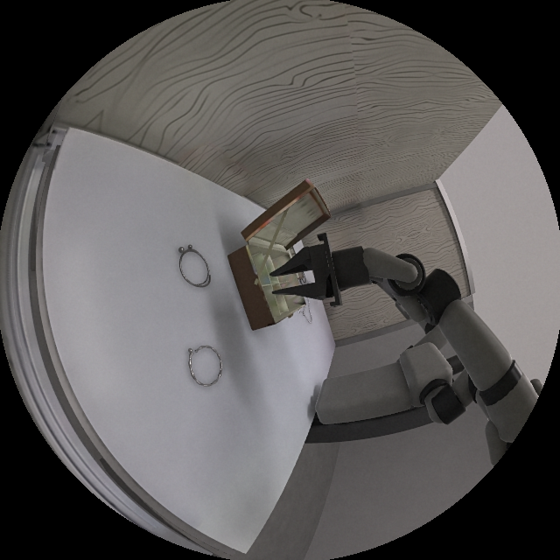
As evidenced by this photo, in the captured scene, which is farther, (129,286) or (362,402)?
(362,402)

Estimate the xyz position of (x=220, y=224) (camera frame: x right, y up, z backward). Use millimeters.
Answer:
(-138, 128, -424)

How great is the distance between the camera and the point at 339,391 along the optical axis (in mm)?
511

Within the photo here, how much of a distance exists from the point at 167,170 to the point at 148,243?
17.9cm

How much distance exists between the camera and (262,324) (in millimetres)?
393

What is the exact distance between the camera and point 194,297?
29.5cm

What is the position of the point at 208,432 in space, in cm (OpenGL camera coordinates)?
(-10.4, -22.3, -21.1)

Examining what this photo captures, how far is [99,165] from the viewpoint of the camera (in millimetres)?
162

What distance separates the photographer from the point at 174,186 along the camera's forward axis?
0.312 m

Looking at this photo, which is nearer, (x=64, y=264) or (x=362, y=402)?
(x=64, y=264)

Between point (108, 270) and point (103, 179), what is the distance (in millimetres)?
139

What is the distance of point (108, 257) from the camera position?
0.172 m

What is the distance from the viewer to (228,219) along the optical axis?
0.466m

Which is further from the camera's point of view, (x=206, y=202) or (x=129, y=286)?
(x=206, y=202)

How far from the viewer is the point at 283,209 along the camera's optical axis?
1.165ft

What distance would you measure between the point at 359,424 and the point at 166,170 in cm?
84.6

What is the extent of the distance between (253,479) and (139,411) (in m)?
0.255
